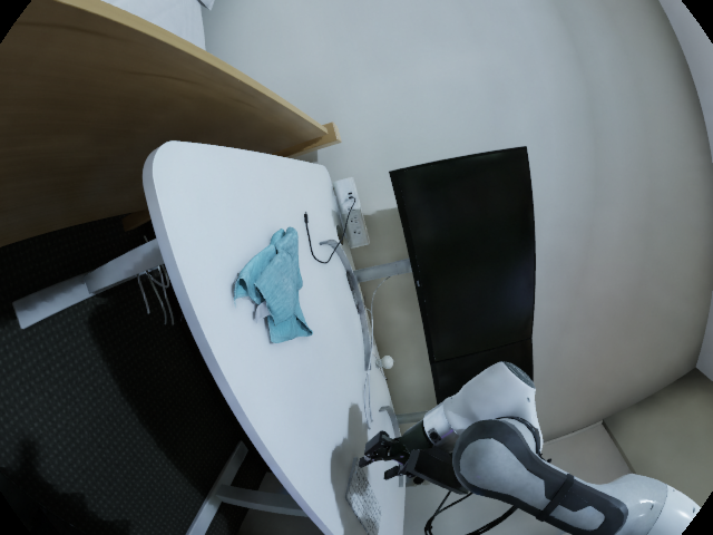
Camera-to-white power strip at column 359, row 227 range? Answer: The camera is separated from the white power strip at column 359, row 227 by 90.5 centimetres.
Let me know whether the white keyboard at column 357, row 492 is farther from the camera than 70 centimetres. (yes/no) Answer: No
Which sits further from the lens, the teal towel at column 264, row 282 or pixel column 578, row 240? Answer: Between pixel column 578, row 240 and the teal towel at column 264, row 282, the more distant from the lens is pixel column 578, row 240.
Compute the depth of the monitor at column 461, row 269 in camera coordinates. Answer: The monitor at column 461, row 269 lies at roughly 74.6 centimetres from the camera.
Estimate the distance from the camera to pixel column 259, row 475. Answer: In camera coordinates, pixel column 259, row 475 has a depth of 140.0 centimetres.
